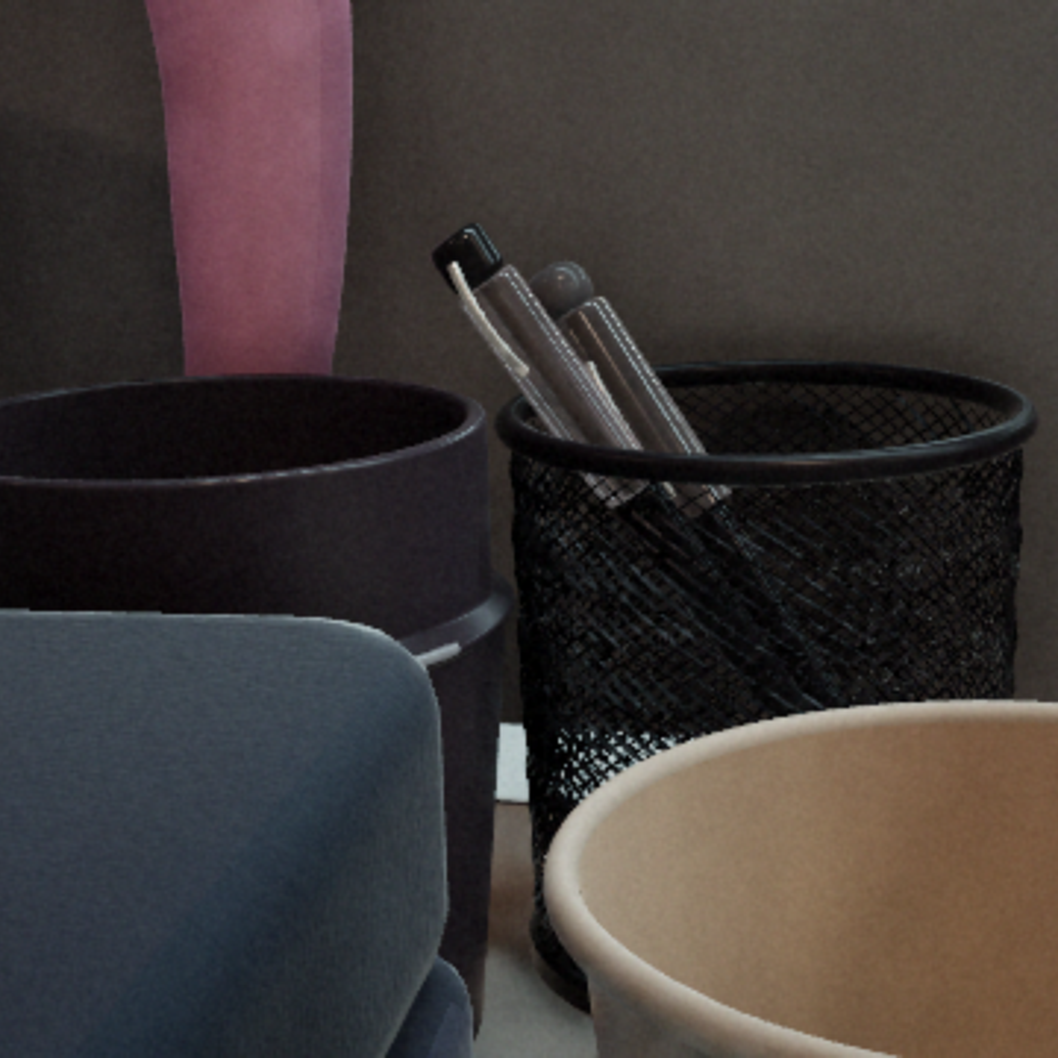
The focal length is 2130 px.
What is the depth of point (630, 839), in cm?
18.4
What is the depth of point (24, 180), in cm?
42.3
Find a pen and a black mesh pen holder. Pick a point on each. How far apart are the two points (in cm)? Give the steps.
Pen: at (456, 260), depth ≈ 33.1 cm
Black mesh pen holder: at (700, 374), depth ≈ 38.3 cm
Offset in the image plane ≈ 4.3 cm
Depth offset = 38.3 - 33.1 = 5.2 cm
Distance = √(offset in the image plane² + depth offset²) = √(4.3² + 5.2²) = 6.7 cm
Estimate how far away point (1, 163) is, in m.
0.423
